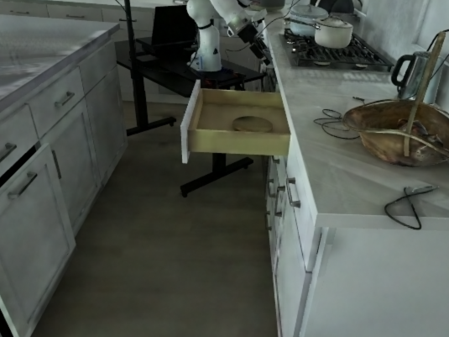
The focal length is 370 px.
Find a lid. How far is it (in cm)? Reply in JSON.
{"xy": [316, 12], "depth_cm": 225.4}
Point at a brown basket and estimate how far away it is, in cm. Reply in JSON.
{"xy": [395, 152], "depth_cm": 100.7}
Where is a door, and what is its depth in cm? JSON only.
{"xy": [293, 298], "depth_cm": 120.0}
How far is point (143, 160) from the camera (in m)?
2.75
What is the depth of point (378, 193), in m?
0.90
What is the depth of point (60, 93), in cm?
162.4
